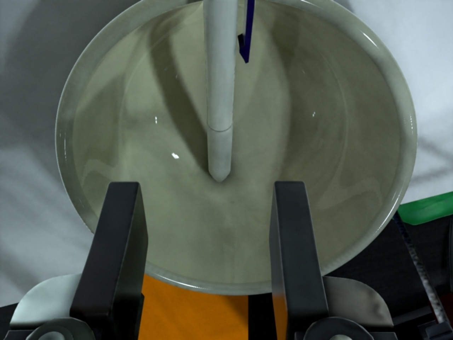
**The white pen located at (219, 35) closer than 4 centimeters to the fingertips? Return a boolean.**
False

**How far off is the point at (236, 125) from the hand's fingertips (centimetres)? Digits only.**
11.3

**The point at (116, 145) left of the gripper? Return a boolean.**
True

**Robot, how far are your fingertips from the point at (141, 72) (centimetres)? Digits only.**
10.5

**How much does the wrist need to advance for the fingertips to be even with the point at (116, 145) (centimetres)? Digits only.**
8.2

